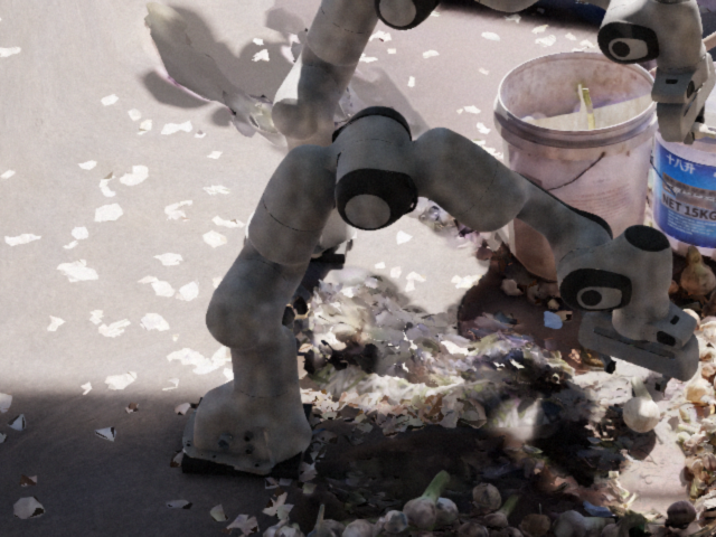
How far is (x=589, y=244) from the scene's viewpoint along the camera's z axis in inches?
102.23

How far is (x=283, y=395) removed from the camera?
2779 millimetres

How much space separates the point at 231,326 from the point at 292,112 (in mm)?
623

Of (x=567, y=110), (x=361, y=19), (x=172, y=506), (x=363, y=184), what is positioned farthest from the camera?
(x=567, y=110)

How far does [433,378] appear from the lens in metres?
2.996

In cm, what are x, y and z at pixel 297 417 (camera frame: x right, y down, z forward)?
(-10.4, 25.5, 283.1)

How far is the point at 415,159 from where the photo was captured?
2444 mm

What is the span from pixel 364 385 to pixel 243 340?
45.5 centimetres

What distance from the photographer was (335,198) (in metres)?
2.520

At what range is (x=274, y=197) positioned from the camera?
2514 millimetres

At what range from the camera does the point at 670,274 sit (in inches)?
101.52

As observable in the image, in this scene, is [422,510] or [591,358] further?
[591,358]

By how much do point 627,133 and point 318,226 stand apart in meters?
0.784

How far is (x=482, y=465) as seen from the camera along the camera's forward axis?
9.344 ft

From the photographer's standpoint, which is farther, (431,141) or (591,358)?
(591,358)

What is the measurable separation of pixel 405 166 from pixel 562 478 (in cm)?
69.7

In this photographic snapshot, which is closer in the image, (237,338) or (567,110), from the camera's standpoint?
(237,338)

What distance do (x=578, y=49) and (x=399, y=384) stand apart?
1.308m

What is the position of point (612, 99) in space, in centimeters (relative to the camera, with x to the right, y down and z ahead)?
(50.7, -33.7, 329.2)

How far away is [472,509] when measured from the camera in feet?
9.072

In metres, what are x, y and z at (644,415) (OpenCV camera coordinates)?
(0.496, 0.254, 2.855)

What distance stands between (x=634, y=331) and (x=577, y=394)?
1.258ft

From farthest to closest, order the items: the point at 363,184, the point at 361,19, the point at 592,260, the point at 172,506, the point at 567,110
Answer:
the point at 567,110 > the point at 361,19 > the point at 172,506 > the point at 592,260 > the point at 363,184
